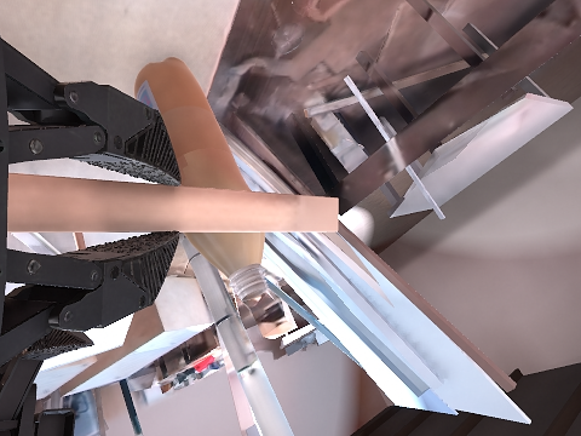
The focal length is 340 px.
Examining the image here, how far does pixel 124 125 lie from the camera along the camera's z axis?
0.129 meters

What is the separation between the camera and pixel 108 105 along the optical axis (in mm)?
119

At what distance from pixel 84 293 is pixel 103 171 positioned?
497mm

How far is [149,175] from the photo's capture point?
17.1cm

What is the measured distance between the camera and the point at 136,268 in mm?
145

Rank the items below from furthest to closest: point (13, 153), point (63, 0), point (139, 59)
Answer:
point (139, 59), point (63, 0), point (13, 153)

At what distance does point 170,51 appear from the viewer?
0.423 meters

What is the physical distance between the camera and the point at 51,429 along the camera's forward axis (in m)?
0.429

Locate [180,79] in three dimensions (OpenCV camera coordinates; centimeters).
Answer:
(-12.7, -15.9, 39.1)

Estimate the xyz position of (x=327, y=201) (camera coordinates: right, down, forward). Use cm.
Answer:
(2.7, -1.3, 26.4)

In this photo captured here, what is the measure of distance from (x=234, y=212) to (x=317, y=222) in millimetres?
70

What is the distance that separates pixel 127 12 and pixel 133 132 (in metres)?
0.316

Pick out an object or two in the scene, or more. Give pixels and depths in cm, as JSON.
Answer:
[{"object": "wooden stick", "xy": [249, 214], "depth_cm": 22.4}]

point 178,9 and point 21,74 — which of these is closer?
point 21,74

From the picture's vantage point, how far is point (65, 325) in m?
0.104

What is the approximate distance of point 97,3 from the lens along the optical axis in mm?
344

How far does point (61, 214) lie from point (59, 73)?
31.5cm

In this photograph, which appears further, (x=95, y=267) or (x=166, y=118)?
(x=166, y=118)
